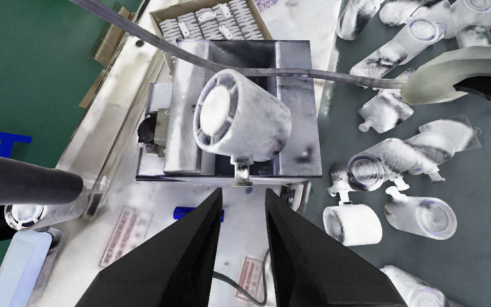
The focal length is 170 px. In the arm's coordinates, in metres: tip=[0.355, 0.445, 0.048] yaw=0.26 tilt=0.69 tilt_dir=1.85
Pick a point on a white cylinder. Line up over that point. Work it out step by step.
White cylinder: at (401, 46)
Spot straight below the gripper: (244, 192)
Error right in the image ≈ 0.277 m
Error up in the image ≈ 0.259 m
Image right, in the arm's axes = (cos(yaw), sin(yaw)) = (cos(0.26), sin(0.26)) = (0.966, 0.257)
Image up, in the arm's axes = (-sin(yaw), cos(yaw)) = (-0.257, 0.966)
Move = error right * image right + error up * image up = 0.277 * (0.966, 0.257) + 0.259 * (-0.257, 0.966) = (0.201, 0.321) m
Goal = tip + move = (0.355, 0.445) + (0.201, 0.321) = (0.556, 0.766) m
Length of the move = sqrt(0.201^2 + 0.321^2) = 0.379 m
Lined up to begin with (within 0.02 m)? 0.379 >= 0.02, so no
